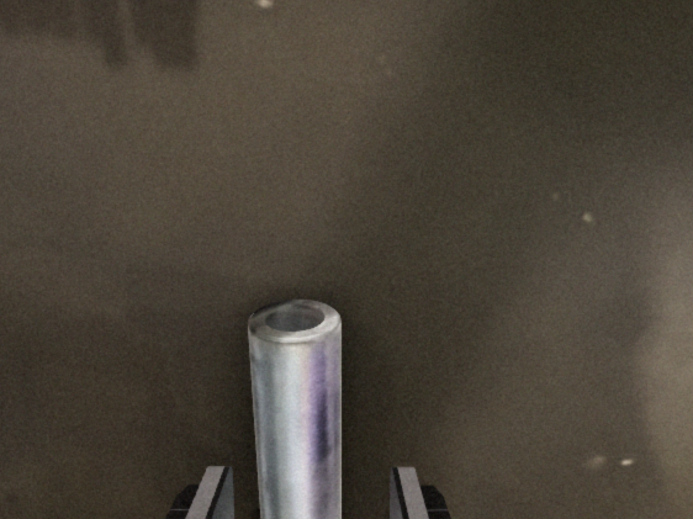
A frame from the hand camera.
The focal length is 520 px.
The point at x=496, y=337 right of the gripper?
yes
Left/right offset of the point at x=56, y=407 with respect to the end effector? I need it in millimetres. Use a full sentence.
In the left-right direction, the point at x=56, y=407 is displaced from the claw by 99 mm left.
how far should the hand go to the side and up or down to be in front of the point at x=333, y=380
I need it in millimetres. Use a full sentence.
Centering the claw on the point at x=333, y=380 means moving it 7 mm right and 30 mm up.
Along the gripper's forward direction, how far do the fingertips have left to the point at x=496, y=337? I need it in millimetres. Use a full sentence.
The approach-axis offset between the TCP and the point at x=496, y=337 is 42 mm.
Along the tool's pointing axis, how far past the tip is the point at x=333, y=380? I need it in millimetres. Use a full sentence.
The forward offset of the point at x=333, y=380 from the gripper's fingertips along the tool axis is 19 mm.
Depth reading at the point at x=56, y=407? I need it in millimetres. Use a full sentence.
The estimated depth of the point at x=56, y=407 from the camera is 199 mm.
